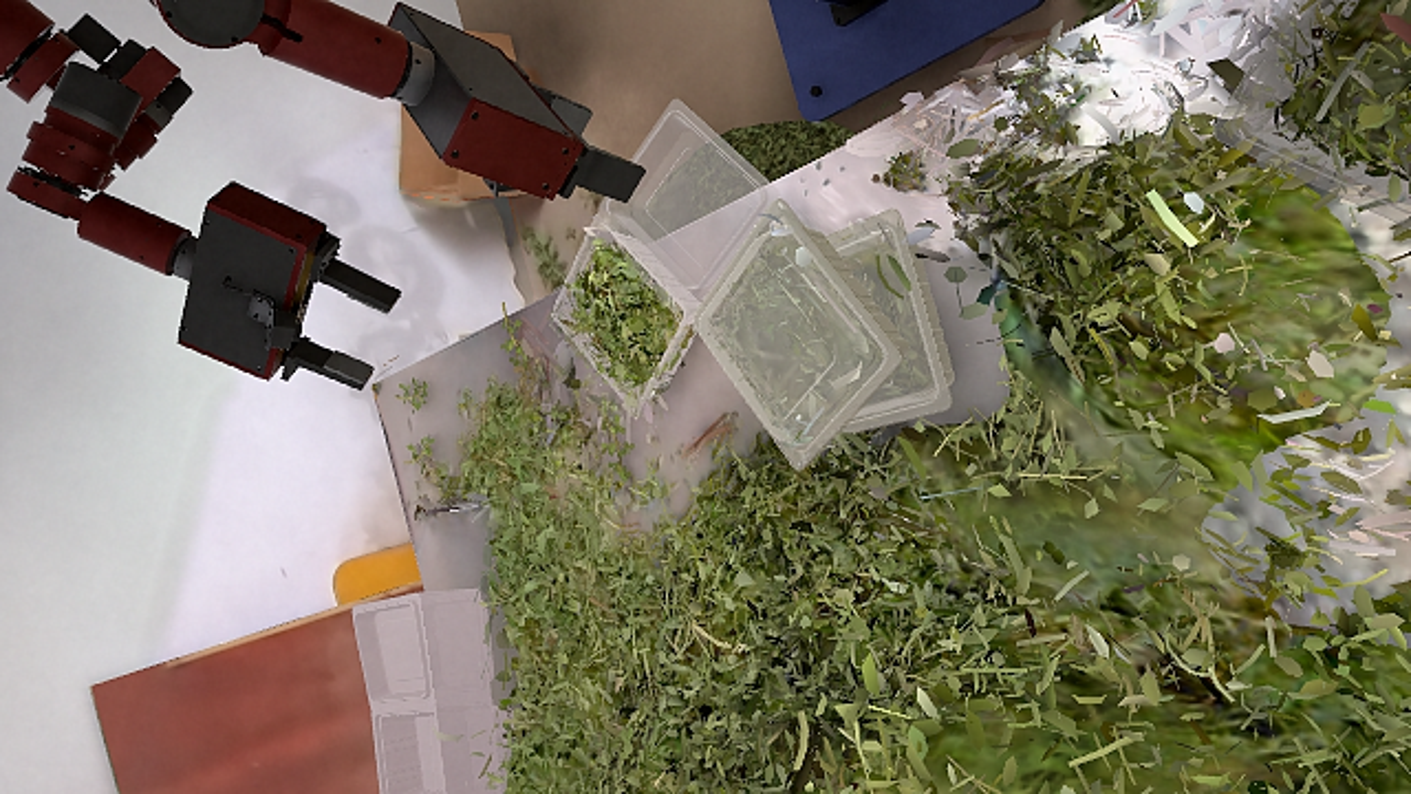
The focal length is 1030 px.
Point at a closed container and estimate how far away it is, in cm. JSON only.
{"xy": [805, 309], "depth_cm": 60.3}
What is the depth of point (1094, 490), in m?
0.617
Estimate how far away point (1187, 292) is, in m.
0.557
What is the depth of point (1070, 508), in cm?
62.6
